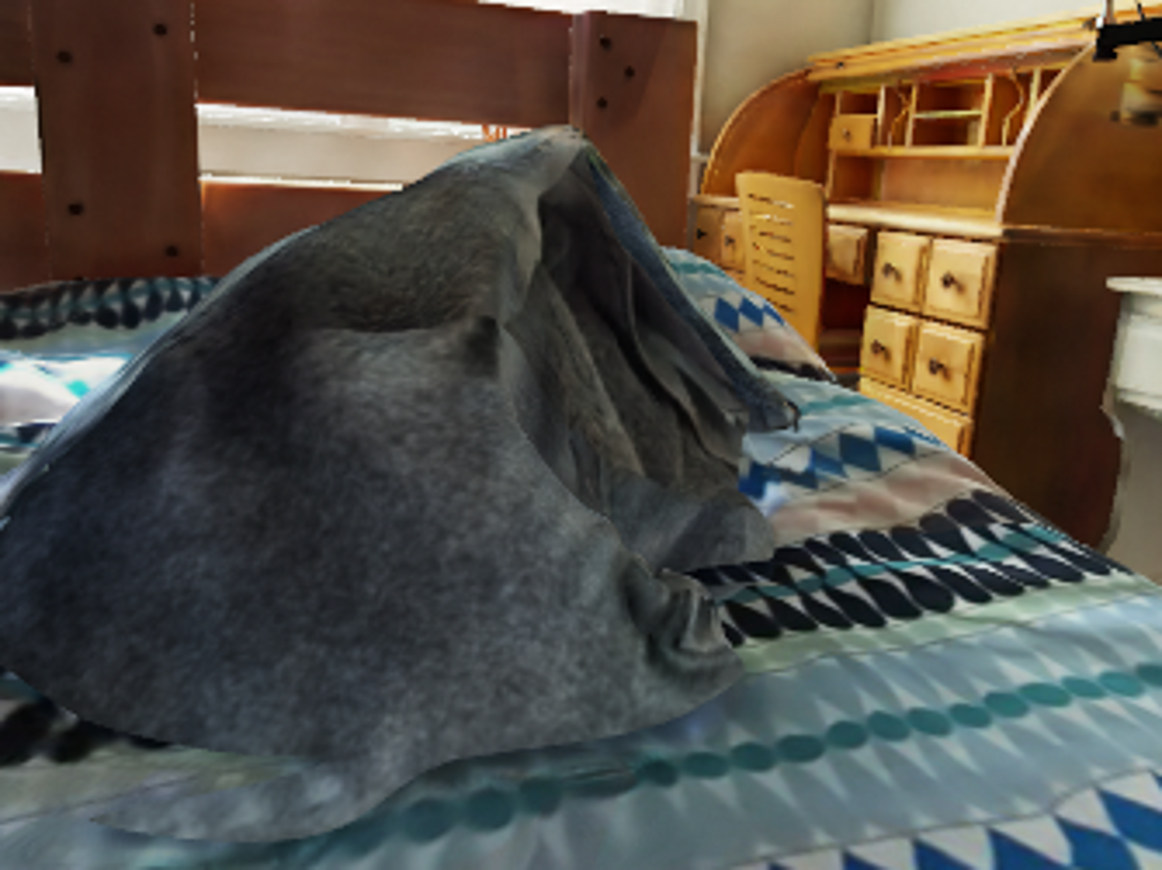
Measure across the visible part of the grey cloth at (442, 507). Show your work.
True size ≈ 31.5 cm
Edge pixels: (144, 738), (703, 306)
Size in the image = √((703 - 144)² + (738 - 306)²) = 706 px
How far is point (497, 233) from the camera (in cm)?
39.6
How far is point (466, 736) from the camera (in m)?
0.30
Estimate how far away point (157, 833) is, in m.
0.27
